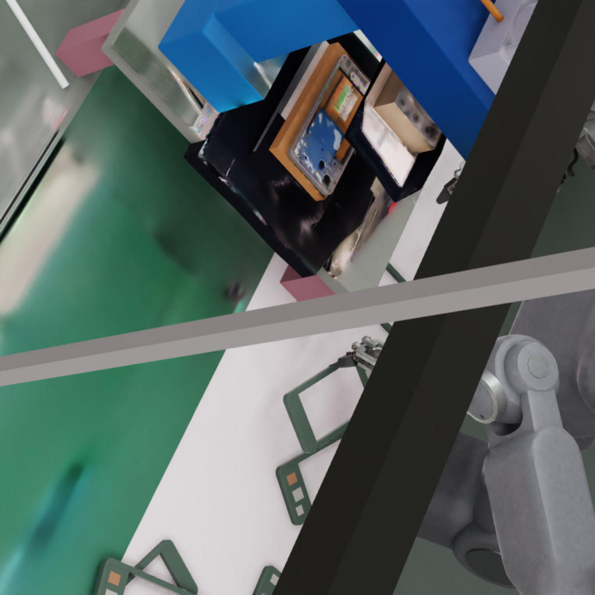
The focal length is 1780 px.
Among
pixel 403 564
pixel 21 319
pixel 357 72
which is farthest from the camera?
pixel 357 72

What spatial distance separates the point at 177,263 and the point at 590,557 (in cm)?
59.6

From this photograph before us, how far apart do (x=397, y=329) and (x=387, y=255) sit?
1177 millimetres

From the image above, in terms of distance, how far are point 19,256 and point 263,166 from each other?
0.30 metres

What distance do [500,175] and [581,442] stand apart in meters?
1.34

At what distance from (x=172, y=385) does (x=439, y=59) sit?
51.6cm

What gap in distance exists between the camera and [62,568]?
1.92 m

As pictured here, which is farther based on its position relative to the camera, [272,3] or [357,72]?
[357,72]

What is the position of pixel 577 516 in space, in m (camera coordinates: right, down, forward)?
(0.291, 0.227, 1.844)

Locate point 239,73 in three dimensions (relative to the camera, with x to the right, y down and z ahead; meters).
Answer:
(-0.063, -0.242, 1.922)

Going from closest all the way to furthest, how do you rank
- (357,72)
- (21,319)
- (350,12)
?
(350,12)
(21,319)
(357,72)

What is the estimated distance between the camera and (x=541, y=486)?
183.8cm

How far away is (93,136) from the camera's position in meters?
2.02

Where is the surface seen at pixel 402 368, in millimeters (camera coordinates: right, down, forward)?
(57, 38, 960)

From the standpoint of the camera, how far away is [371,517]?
90.4 centimetres

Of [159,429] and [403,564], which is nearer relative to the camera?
[403,564]

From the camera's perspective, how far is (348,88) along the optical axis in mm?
2090

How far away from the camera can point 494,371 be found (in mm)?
1882

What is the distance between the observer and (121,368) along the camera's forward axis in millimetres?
2008

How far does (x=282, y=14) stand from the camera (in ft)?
6.10

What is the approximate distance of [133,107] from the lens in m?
2.07

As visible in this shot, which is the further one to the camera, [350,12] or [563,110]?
[350,12]

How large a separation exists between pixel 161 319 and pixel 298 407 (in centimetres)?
19.6
